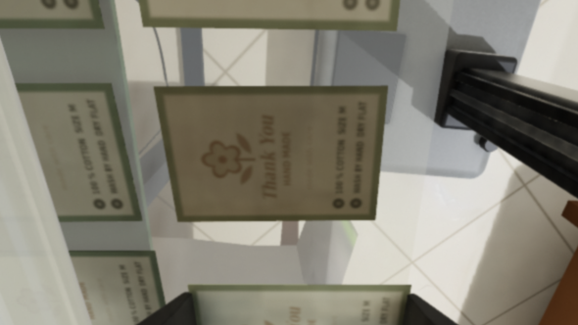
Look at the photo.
1. vertical offset, wrist-cam image, gripper line to the cream card at pixel (x=252, y=161)
Use centimetres. Reply in plain English.
Nudge it 4.3 centimetres up.
2. Measured only along the gripper's pointing direction, how far away from the fingertips is the cream card at pixel (x=252, y=161)? Use centimetres. Reply in plain English.
Something like 1.5 centimetres.
3. Find the left/right offset of the cream card at pixel (x=252, y=161) relative to the tips of the gripper. Use centimetres. Reply in plain English.
1.4 centimetres to the left, approximately.
